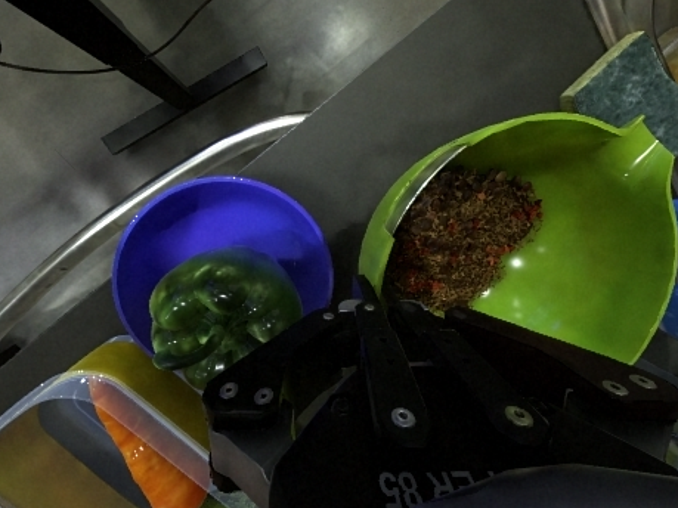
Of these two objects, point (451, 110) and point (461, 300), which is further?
point (461, 300)

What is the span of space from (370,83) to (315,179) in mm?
85

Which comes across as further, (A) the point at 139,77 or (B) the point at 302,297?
(A) the point at 139,77

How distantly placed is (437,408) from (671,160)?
0.210m

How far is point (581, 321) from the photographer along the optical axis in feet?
0.779

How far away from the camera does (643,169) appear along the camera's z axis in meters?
0.187

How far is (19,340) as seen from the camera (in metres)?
0.961

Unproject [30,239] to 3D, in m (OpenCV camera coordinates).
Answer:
(-1.097, -0.056, 0.868)

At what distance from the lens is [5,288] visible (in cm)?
89.6

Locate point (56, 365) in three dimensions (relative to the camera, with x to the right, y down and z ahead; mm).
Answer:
(-228, 86, 214)

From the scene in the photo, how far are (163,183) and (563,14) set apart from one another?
38.2cm

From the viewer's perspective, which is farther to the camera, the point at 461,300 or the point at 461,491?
the point at 461,300

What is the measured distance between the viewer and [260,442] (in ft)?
0.246

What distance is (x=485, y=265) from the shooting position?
263 mm

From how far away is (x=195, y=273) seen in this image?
14.1 centimetres

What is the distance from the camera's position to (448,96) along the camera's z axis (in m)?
0.225

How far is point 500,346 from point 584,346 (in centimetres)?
16.6
